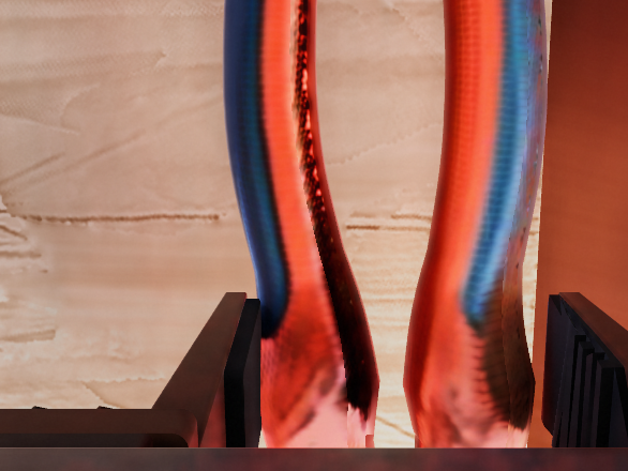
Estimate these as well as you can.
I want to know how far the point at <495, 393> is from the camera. 5.6 inches
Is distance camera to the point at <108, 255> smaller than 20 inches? yep
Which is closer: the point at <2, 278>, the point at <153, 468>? the point at <153, 468>
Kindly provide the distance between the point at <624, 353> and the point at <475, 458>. 2.2 inches
